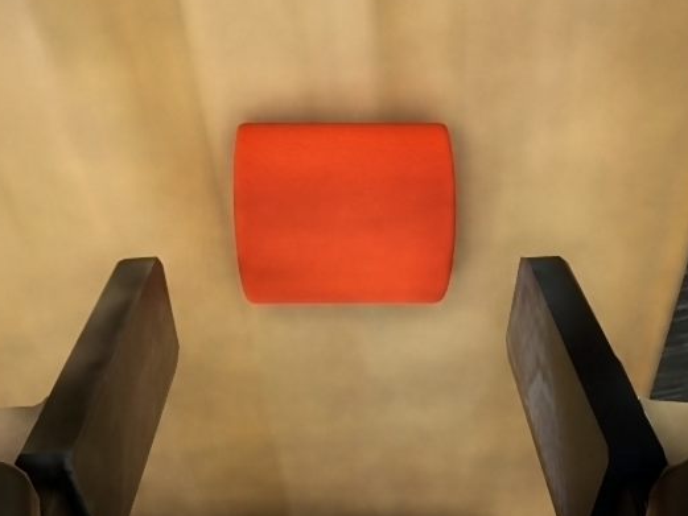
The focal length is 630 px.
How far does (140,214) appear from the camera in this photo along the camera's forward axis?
12.9 centimetres

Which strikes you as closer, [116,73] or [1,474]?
[1,474]

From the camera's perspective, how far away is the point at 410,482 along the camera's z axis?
0.180m

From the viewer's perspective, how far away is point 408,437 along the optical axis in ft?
0.555

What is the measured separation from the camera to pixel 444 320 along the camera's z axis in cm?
14.5

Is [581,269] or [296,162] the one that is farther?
[581,269]

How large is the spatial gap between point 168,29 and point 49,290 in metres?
0.068

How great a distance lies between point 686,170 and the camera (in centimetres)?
12.2

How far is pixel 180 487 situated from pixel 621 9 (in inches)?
6.40

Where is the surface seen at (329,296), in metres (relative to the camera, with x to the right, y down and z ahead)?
(-0.003, 0.007, 0.120)

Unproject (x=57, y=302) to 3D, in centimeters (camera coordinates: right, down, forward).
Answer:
(-6.5, 1.0, 14.2)

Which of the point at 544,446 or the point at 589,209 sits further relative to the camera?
the point at 589,209

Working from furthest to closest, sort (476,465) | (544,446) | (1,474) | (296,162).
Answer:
(476,465) → (296,162) → (544,446) → (1,474)

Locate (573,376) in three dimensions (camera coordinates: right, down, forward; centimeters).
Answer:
(2.8, 1.4, 7.6)

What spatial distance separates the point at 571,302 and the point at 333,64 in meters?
0.058

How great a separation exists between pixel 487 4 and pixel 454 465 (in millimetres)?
123

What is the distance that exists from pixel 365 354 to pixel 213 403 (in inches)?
1.66

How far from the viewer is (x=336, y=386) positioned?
0.158 m

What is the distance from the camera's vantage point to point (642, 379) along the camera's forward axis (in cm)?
15.6

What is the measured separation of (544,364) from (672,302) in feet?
0.236

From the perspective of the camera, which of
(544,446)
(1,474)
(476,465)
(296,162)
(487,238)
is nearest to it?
(1,474)

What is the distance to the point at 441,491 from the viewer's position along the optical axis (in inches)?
7.20

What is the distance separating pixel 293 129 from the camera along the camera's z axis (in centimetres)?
11.3
